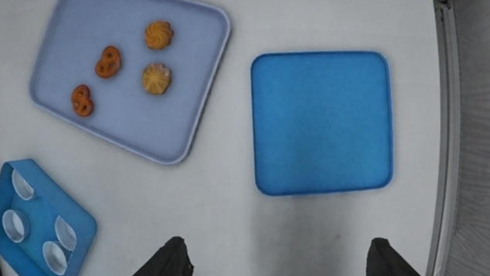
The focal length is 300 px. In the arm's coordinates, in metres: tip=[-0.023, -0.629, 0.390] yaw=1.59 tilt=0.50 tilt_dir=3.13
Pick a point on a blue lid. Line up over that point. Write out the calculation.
Blue lid: pixel (312, 100)
Where the gripper would land: (275, 156)
Gap right in the image ~ 0.048 m
Gap up in the image ~ 0.072 m
Image right, in the arm's axes = (cos(yaw), sin(yaw)) = (cos(1.59), sin(1.59)) = (-0.019, 1.000)
Image up, in the arm's axes = (-sin(yaw), cos(yaw)) = (-1.000, -0.019)
Move = gap right * image right + gap up * image up = 0.048 * (-0.019, 1.000) + 0.072 * (-1.000, -0.019) = (-0.073, 0.047) m
Goal = tip + move = (-0.023, -0.629) + (-0.073, 0.047) = (-0.096, -0.582) m
Distance to move = sqrt((-0.073)**2 + 0.047**2) = 0.087 m
Already lined up (within 0.02 m)? 0.087 >= 0.02, so no
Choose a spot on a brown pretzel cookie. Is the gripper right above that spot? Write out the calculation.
Brown pretzel cookie: pixel (105, 73)
Where the gripper would land: (275, 156)
Gap right in the image ~ -0.241 m
Gap up in the image ~ 0.111 m
Image right, in the arm's axes = (cos(yaw), sin(yaw)) = (cos(1.59), sin(1.59)) = (-0.019, 1.000)
Image up, in the arm's axes = (-sin(yaw), cos(yaw)) = (-1.000, -0.019)
Move = gap right * image right + gap up * image up = -0.241 * (-0.019, 1.000) + 0.111 * (-1.000, -0.019) = (-0.106, -0.243) m
Goal = tip + move = (-0.023, -0.629) + (-0.106, -0.243) = (-0.129, -0.872) m
Distance to move = sqrt((-0.106)**2 + (-0.243)**2) = 0.265 m
Lined up (within 0.02 m)? 0.265 >= 0.02, so no
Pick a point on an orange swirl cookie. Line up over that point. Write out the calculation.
Orange swirl cookie: pixel (160, 36)
Where the gripper would land: (275, 156)
Gap right in the image ~ -0.154 m
Gap up in the image ~ 0.158 m
Image right, in the arm's axes = (cos(yaw), sin(yaw)) = (cos(1.59), sin(1.59)) = (-0.019, 1.000)
Image up, in the arm's axes = (-sin(yaw), cos(yaw)) = (-1.000, -0.019)
Move = gap right * image right + gap up * image up = -0.154 * (-0.019, 1.000) + 0.158 * (-1.000, -0.019) = (-0.155, -0.157) m
Goal = tip + move = (-0.023, -0.629) + (-0.155, -0.157) = (-0.178, -0.786) m
Distance to move = sqrt((-0.155)**2 + (-0.157)**2) = 0.221 m
Already lined up (within 0.02 m)? 0.221 >= 0.02, so no
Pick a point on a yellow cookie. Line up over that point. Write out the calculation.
Yellow cookie: pixel (160, 83)
Where the gripper would land: (275, 156)
Gap right in the image ~ -0.153 m
Gap up in the image ~ 0.095 m
Image right, in the arm's axes = (cos(yaw), sin(yaw)) = (cos(1.59), sin(1.59)) = (-0.019, 1.000)
Image up, in the arm's axes = (-sin(yaw), cos(yaw)) = (-1.000, -0.019)
Move = gap right * image right + gap up * image up = -0.153 * (-0.019, 1.000) + 0.095 * (-1.000, -0.019) = (-0.092, -0.155) m
Goal = tip + move = (-0.023, -0.629) + (-0.092, -0.155) = (-0.115, -0.784) m
Distance to move = sqrt((-0.092)**2 + (-0.155)**2) = 0.180 m
Already lined up (within 0.02 m)? 0.180 >= 0.02, so no
